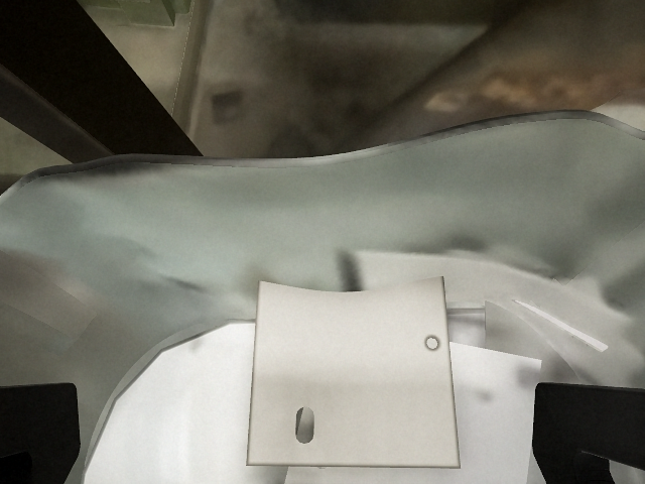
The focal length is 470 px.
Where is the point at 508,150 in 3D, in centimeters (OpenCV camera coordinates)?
(4.9, -2.4, 12.3)

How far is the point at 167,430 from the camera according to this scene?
18.6 cm

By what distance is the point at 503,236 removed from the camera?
0.16 metres

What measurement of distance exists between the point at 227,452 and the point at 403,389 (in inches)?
2.92

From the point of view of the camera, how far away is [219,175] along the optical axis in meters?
0.13

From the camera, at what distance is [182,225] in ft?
0.51

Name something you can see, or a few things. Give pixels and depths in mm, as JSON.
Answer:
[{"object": "small silver plate", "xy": [310, 346], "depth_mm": 173}]

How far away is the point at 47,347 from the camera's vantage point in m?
0.18

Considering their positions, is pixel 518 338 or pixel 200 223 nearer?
pixel 200 223

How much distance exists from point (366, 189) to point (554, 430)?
0.07 meters

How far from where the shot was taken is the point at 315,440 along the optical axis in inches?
6.36

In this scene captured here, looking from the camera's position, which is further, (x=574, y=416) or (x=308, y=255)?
(x=308, y=255)

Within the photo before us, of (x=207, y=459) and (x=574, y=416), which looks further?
(x=207, y=459)

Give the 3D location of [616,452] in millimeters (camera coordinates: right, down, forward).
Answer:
(41, 29, 66)

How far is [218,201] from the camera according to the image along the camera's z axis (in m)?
0.14

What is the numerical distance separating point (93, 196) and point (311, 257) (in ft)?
0.23

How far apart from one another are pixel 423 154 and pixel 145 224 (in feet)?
0.30

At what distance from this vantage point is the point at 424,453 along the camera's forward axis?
160 millimetres
